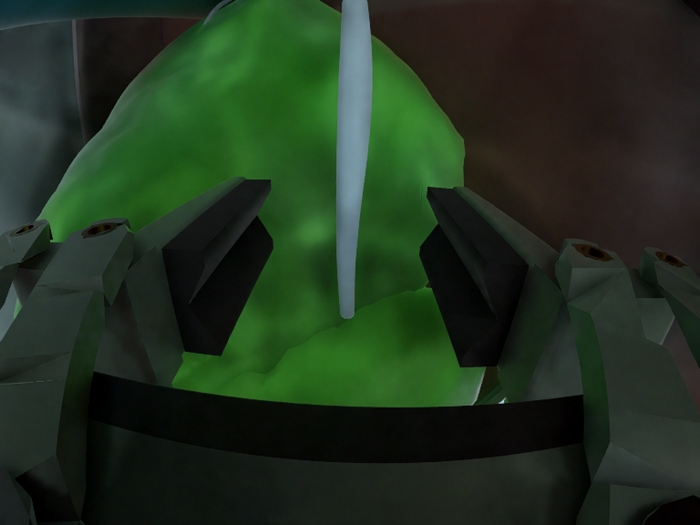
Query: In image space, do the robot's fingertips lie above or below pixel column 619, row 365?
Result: The robot's fingertips appear above pixel column 619, row 365 in the photo.
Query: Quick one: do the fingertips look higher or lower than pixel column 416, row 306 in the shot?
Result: The fingertips are higher in the shot.
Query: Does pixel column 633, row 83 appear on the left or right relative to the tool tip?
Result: My answer: right.
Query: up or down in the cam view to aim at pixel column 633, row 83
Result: Direction: up.
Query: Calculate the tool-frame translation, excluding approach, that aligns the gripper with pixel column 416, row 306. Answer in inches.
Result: Go 1.1 inches right and 1.7 inches down.
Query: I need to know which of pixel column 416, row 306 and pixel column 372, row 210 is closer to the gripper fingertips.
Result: That would be pixel column 372, row 210.
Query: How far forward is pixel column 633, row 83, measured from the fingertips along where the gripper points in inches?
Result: About 4.3 inches along the axis.
